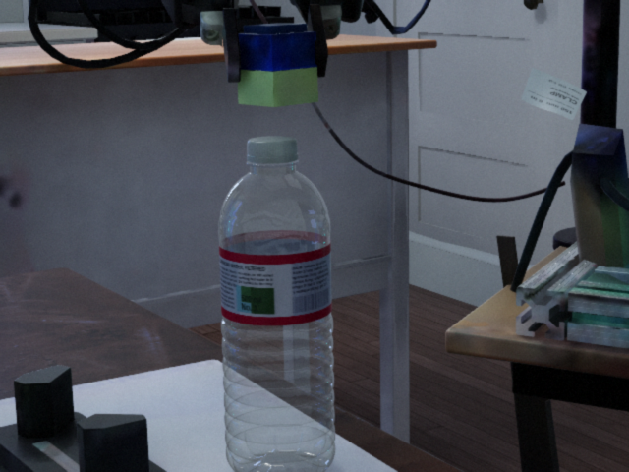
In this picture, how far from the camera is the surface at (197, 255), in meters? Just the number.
2.2
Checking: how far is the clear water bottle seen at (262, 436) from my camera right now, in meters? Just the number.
0.7
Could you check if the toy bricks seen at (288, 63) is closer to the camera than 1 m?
Yes.
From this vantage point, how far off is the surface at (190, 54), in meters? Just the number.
2.1
